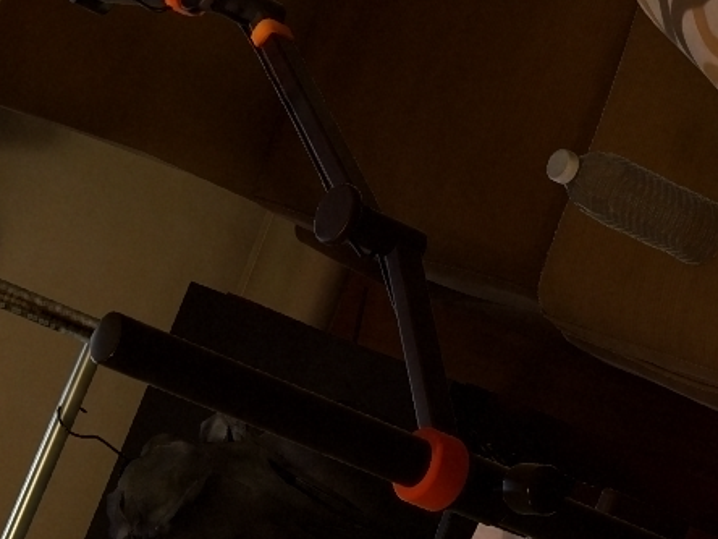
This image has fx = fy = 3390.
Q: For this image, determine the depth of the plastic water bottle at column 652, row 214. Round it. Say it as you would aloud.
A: Three hundred three centimetres
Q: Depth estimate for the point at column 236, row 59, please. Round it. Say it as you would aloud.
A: Three hundred eighty-two centimetres
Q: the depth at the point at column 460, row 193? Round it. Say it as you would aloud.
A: Three hundred forty-eight centimetres
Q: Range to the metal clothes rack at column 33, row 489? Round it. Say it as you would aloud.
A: Three hundred fourteen centimetres
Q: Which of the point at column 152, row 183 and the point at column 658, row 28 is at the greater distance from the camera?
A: The point at column 152, row 183
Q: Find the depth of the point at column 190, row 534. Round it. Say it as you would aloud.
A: Three hundred fifteen centimetres
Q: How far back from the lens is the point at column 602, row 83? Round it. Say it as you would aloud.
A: Three hundred thirty-five centimetres
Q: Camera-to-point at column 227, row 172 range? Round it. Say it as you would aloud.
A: Three hundred eighty-four centimetres
